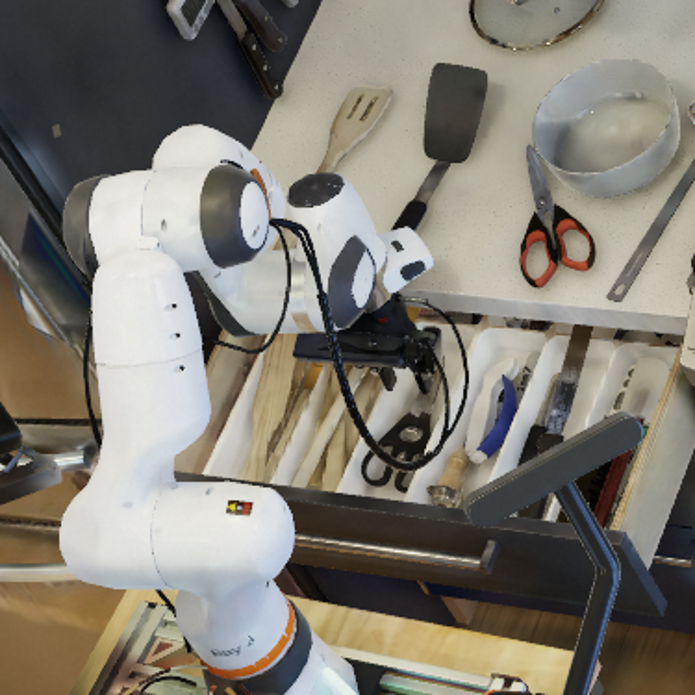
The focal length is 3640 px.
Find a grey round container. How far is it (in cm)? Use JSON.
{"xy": [608, 110], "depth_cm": 437.0}
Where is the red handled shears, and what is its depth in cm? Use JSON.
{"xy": [569, 221], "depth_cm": 427.7}
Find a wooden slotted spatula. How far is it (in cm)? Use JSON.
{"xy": [340, 134], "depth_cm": 450.6}
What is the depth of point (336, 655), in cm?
398.1
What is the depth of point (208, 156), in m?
3.798
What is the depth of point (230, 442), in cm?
445.6
